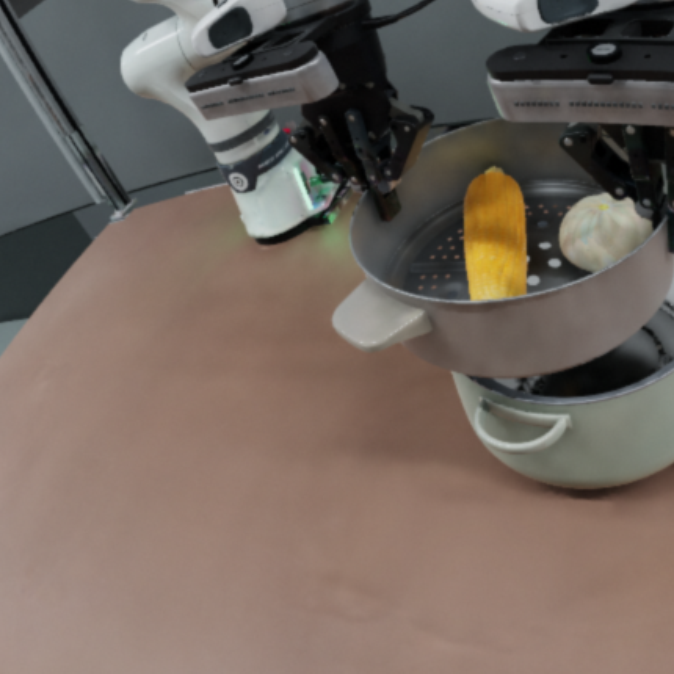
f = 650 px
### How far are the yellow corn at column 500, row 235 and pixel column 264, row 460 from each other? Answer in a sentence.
From the yellow corn at column 500, row 235 to pixel column 264, row 460 it is 397 millimeters.

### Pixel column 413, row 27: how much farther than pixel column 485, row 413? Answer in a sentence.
In this image, pixel column 413, row 27 is behind pixel column 485, row 413 by roughly 1014 millimeters.

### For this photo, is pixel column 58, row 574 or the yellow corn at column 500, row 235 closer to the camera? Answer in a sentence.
Of pixel column 58, row 574 and the yellow corn at column 500, row 235, nearest the camera position is the yellow corn at column 500, row 235.

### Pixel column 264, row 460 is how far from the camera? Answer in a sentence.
The z-distance from the camera to pixel column 264, row 460 is 735 millimeters.

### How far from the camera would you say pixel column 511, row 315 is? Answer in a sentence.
Pixel column 511, row 315 appears at a camera distance of 388 millimeters.

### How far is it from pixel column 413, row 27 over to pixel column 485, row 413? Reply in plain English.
Straight-line distance, pixel column 413, row 27 to pixel column 485, row 413: 1312 millimeters.

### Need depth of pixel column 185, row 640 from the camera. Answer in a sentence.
By my estimate, pixel column 185, row 640 is 605 millimeters from the camera.

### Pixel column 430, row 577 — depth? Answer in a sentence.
Looking through the camera, pixel column 430, row 577 is about 536 millimeters away.

